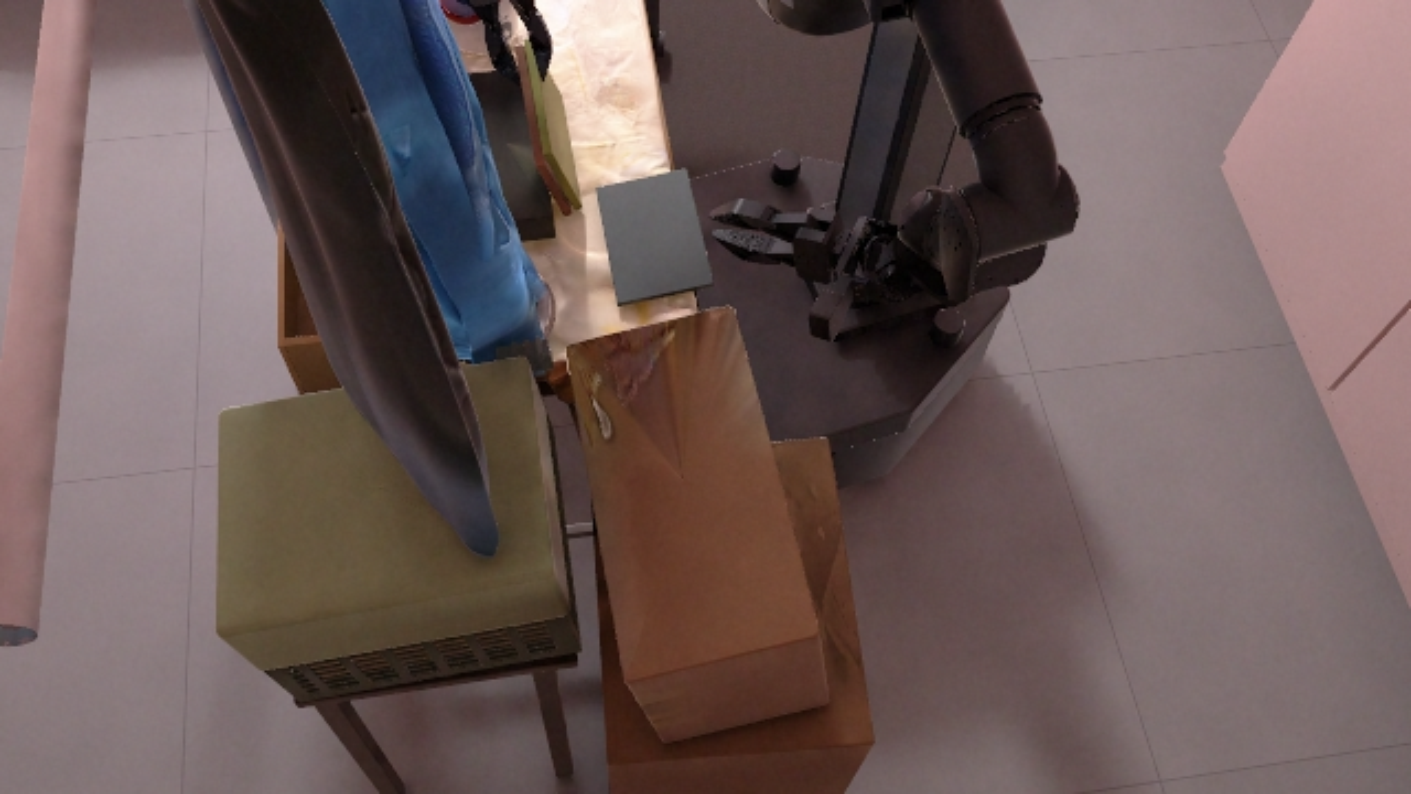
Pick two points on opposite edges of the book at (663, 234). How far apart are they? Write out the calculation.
Actual span ≈ 13.0 cm
Edges: (606, 247), (701, 227)
Apparent span = √((701 − 606)² + (247 − 227)²) = 97 px
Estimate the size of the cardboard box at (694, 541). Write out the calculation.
Actual span ≈ 48.6 cm
Edges: (642, 324), (738, 725)
Apparent span = √((738 − 642)² + (725 − 324)²) = 412 px
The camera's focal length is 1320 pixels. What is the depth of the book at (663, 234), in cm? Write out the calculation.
Distance from the camera = focal length × actual span / apparent span = 1320 × 13.0 / 97 = 176.9 cm
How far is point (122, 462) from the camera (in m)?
2.424
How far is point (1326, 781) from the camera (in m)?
2.234
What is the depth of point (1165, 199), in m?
2.831
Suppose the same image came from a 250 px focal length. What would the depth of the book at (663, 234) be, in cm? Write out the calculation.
Distance from the camera = focal length × actual span / apparent span = 250 × 13.0 / 97 = 33.5 cm
